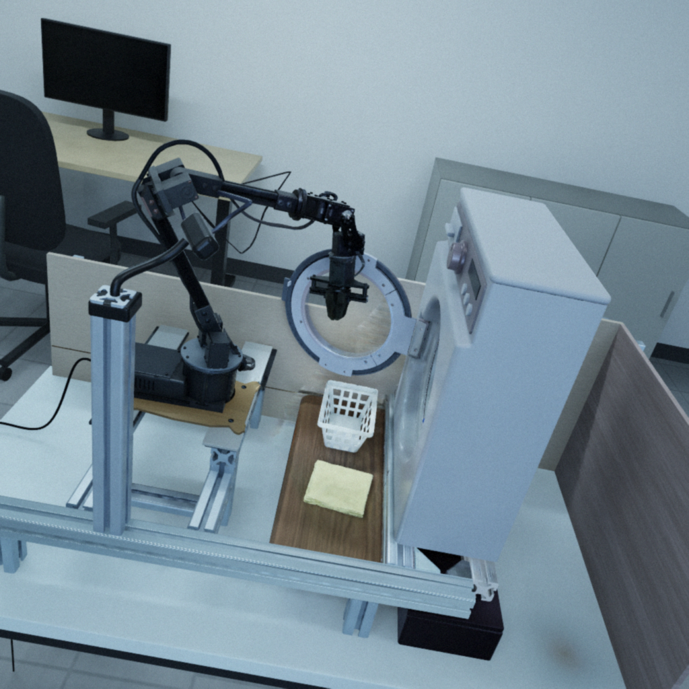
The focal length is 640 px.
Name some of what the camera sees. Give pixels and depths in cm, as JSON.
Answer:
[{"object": "yellow folded cloth", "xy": [340, 490], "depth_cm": 107.5}, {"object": "white basket", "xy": [340, 429], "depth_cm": 113.7}, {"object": "washing machine dial", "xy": [454, 252], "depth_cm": 90.8}]

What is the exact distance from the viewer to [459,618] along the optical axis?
913 millimetres

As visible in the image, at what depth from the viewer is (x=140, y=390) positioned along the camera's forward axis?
3.375ft

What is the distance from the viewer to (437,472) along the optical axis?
88.2 cm

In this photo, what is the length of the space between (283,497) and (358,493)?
0.420 ft

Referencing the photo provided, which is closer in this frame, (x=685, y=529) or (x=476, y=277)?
(x=476, y=277)

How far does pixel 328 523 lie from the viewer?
1017 mm

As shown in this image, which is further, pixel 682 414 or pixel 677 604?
pixel 682 414

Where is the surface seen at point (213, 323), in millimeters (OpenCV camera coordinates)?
(-204, -32, 1001)

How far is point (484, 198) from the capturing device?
1028mm

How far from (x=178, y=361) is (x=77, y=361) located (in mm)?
175

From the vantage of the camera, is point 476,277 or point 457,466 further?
point 457,466

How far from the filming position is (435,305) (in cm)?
106.9

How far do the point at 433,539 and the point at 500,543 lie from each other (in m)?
0.097

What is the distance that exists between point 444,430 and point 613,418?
0.469 meters

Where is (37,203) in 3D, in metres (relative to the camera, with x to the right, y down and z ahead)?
(-1.064, -0.488, 2.221)

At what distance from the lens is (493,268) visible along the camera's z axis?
2.472 feet

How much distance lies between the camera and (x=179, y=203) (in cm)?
84.5
